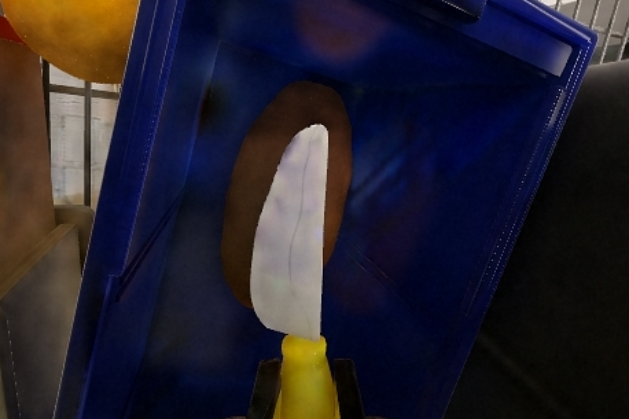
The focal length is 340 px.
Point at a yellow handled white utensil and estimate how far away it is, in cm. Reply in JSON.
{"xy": [289, 232], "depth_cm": 12.0}
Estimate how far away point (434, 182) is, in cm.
15.5
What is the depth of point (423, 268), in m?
0.150
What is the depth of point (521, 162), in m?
0.117
